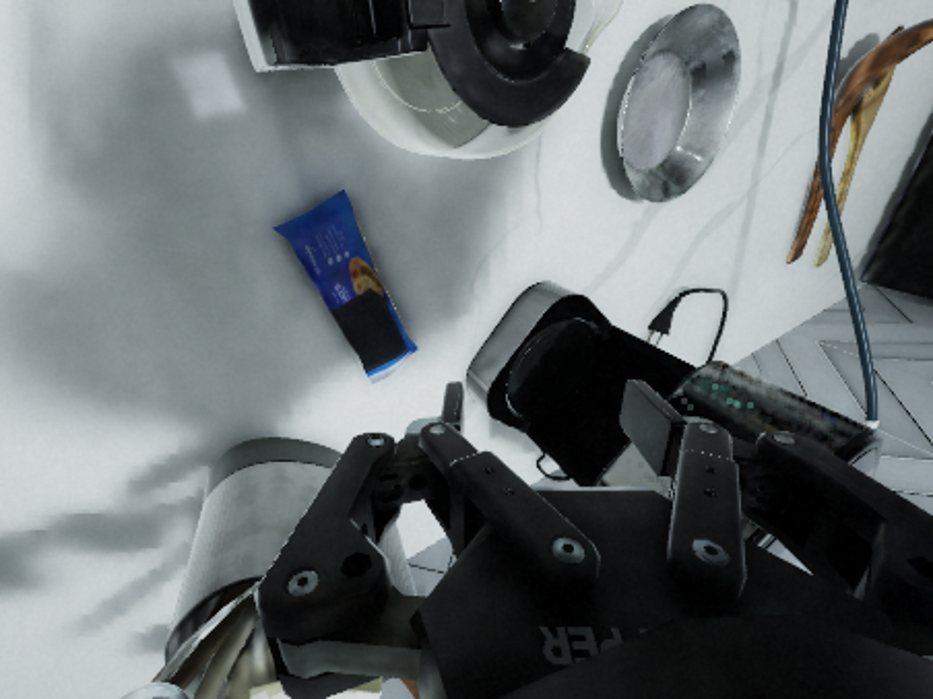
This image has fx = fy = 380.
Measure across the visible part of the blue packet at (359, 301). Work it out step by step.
True span ≈ 13.8 cm
Edge pixels: (309, 210), (396, 368)
Span in pixels = √((396 − 309)² + (368 − 210)²) = 180 px
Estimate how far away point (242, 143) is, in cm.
21.8
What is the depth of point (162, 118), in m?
0.20
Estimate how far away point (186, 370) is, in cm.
26.2
